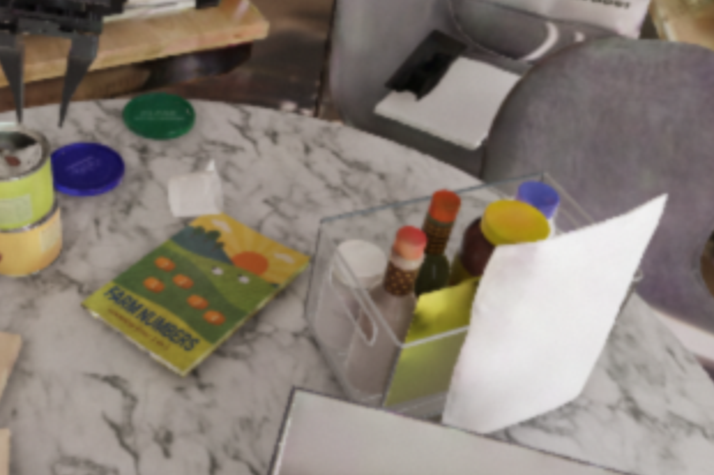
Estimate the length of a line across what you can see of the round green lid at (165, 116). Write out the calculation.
Physical size ≈ 8.7 cm
Endpoints: (122, 116), (195, 116)
Size in the image = 195 − 122 = 73 px
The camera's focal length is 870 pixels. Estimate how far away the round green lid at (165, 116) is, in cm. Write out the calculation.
Distance from the camera = focal length × physical size / size in the image = 870 × 8.7 / 73 = 103.7 cm
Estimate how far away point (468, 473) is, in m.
0.653
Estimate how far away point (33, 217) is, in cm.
80.1
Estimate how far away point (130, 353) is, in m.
0.788
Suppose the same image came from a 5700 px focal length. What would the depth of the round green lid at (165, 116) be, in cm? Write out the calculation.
Distance from the camera = focal length × physical size / size in the image = 5700 × 8.7 / 73 = 679.3 cm
